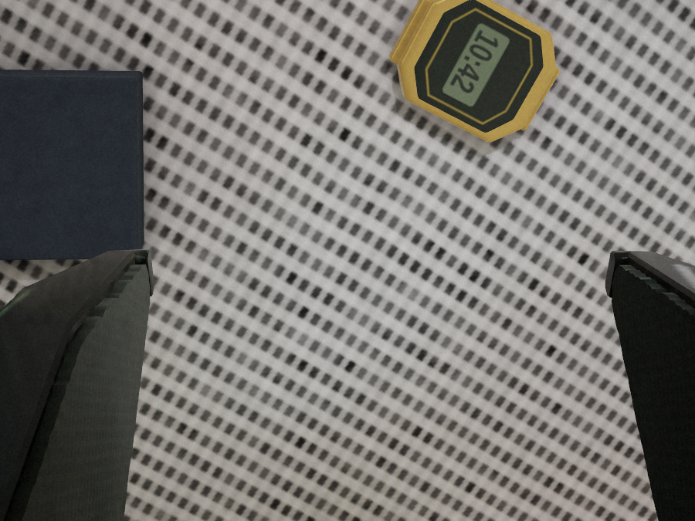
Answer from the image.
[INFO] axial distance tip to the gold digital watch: 12.7 centimetres
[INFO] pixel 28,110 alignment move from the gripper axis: left: 7.8 centimetres, then down: 3.3 centimetres
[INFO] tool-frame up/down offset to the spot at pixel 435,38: down: 2.1 centimetres
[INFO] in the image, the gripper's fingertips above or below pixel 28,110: below
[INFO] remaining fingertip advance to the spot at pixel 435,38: 12.7 centimetres
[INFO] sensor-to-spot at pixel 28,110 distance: 22.4 centimetres
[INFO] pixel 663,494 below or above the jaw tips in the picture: below
